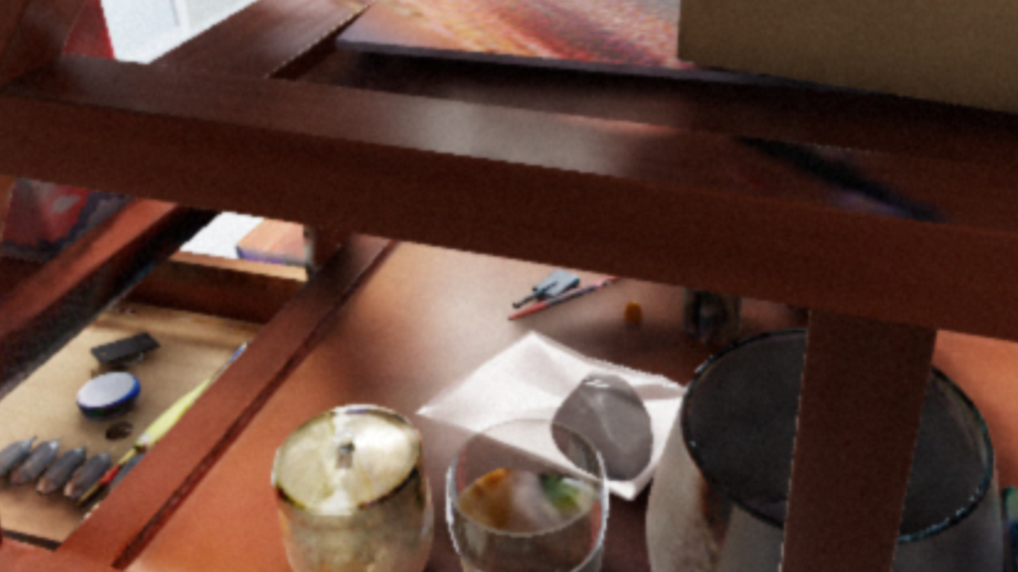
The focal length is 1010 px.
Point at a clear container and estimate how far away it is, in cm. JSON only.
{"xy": [516, 477], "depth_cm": 44.3}
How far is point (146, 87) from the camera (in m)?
0.276
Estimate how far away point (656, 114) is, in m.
0.272
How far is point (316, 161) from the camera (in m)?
0.252
